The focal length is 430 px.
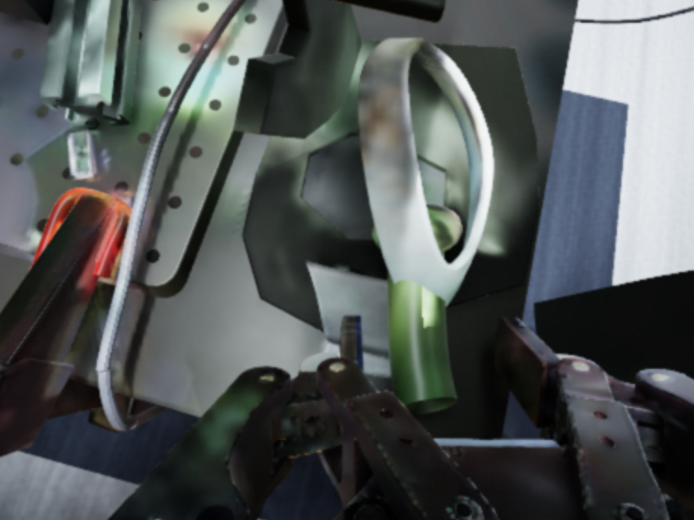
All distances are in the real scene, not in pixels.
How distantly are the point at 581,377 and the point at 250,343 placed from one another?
0.129 m

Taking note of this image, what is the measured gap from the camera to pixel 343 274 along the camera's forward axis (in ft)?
0.589

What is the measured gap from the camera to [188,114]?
19.7 cm

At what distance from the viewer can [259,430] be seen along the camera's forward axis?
9.9 cm

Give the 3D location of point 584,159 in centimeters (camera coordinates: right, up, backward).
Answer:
(63.3, 27.1, -112.1)

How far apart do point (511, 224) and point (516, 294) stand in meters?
0.032

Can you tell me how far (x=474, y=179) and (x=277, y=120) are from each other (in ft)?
0.309

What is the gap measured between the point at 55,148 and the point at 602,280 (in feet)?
3.807

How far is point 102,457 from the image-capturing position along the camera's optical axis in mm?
967

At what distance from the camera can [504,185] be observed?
201mm

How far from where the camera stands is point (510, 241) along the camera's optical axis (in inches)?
7.71

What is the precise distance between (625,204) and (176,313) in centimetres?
121.9

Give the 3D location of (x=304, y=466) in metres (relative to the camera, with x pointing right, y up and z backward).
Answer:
(-0.092, -0.450, -0.970)

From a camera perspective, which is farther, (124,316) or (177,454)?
(124,316)

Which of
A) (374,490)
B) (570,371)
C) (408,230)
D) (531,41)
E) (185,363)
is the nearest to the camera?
(374,490)

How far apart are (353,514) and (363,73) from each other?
0.461 ft

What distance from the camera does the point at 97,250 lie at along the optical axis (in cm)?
17.3

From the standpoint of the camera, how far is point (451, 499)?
0.070m

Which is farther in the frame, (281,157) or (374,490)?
(281,157)

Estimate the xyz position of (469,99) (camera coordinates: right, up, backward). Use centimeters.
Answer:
(4.8, 6.3, -16.2)

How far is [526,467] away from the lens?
85 mm

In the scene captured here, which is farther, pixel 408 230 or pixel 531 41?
pixel 531 41

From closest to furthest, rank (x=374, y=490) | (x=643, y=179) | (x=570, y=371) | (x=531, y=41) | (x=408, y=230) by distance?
(x=374, y=490)
(x=570, y=371)
(x=408, y=230)
(x=531, y=41)
(x=643, y=179)
